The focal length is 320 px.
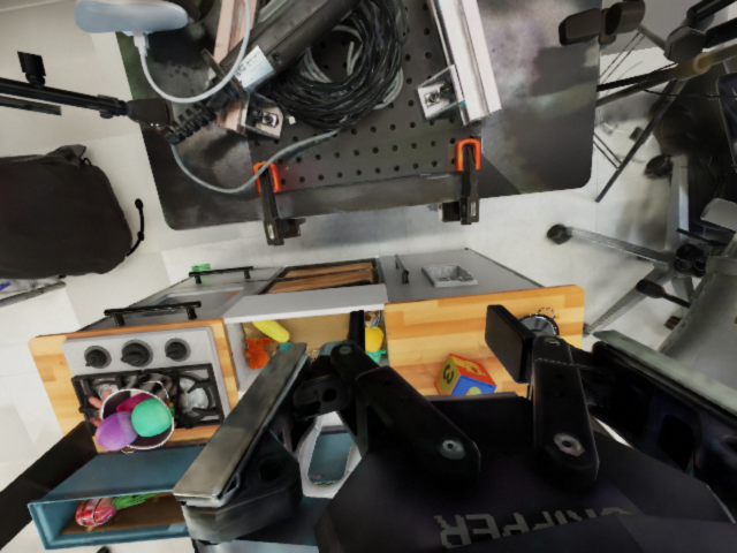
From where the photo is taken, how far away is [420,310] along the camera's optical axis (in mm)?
632

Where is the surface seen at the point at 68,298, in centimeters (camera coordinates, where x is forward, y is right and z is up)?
(121.5, -114.6, -8.6)

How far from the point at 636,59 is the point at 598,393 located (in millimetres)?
1427

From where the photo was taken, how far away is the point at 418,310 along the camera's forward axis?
63.2 centimetres

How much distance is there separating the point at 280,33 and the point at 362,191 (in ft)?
0.635

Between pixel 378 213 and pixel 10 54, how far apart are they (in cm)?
127.4

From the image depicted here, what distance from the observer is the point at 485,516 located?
6.1cm

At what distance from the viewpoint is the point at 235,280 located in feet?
3.345

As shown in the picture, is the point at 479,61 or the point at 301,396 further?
the point at 479,61

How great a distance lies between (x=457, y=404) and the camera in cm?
9.3

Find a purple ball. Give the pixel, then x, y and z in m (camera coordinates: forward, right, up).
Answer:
(118, 426), at (0.546, -0.430, -0.258)

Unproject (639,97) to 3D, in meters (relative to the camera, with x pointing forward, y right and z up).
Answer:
(1.064, 0.908, 0.599)

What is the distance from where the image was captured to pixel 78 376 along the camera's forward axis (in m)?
0.638

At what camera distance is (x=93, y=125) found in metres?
1.065

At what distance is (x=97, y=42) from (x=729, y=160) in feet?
6.818

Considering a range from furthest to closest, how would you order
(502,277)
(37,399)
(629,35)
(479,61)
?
1. (37,399)
2. (629,35)
3. (502,277)
4. (479,61)

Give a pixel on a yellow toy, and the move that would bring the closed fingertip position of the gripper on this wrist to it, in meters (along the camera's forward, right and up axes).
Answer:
[276, 334], offset (0.527, -0.230, -0.105)

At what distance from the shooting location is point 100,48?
1.010 metres

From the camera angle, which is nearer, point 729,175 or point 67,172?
point 67,172
